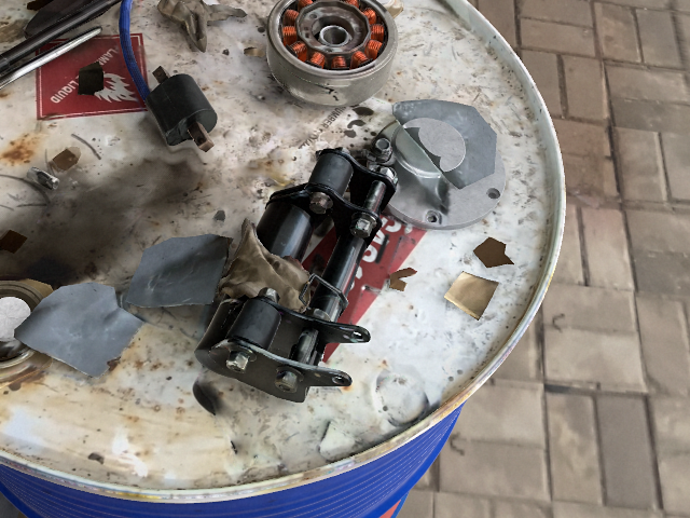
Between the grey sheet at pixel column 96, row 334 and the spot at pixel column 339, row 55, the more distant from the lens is the spot at pixel column 339, row 55.
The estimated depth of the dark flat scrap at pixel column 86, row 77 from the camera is 69.4 centimeters.
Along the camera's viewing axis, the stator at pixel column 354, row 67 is 69.1 centimeters out.
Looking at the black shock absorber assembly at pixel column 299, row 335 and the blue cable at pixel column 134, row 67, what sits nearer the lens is the black shock absorber assembly.
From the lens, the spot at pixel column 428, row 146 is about 68.4 centimeters away.
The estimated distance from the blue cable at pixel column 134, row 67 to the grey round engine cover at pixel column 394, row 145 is 23.2 centimeters.
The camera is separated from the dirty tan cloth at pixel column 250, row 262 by 56.8 centimeters.
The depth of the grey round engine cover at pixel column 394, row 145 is 68.2 centimeters.
